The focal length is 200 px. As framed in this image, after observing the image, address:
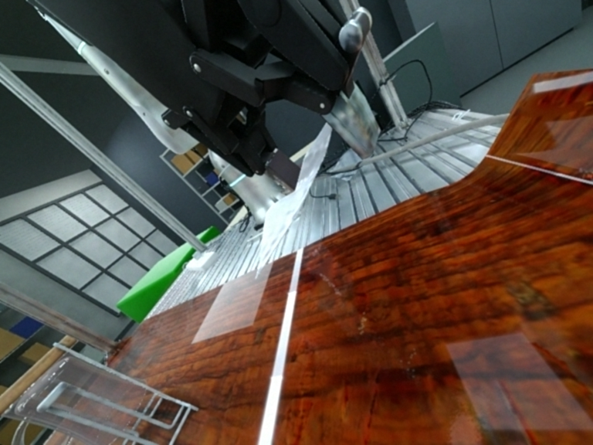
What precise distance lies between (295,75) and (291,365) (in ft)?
0.957

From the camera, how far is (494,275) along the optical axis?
19.1 cm

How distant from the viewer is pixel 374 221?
1.195 ft

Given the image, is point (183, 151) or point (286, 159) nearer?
point (286, 159)

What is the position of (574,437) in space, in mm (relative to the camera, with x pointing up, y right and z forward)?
(-120, 155, 112)

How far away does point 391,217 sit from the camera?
0.343 m

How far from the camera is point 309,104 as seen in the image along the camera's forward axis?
94 mm

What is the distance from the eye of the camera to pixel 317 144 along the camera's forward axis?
4.87 inches

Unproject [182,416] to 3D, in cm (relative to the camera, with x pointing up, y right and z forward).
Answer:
(-28.5, -16.8, 29.6)

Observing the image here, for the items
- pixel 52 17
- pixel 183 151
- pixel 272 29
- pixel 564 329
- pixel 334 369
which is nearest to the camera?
pixel 272 29

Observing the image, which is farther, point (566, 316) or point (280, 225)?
point (566, 316)

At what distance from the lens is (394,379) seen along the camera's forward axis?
178mm

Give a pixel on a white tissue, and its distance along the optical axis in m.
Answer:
(316,156), 0.121 m

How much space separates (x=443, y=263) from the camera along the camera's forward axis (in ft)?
0.751

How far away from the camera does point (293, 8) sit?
2.69 inches

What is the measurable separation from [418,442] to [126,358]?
0.780 metres

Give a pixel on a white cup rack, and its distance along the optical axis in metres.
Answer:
(10, 394), 0.214 metres

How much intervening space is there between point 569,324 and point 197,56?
0.918ft

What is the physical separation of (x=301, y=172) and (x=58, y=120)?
1.176 m

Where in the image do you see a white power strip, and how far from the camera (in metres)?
[199,261], 0.817 metres
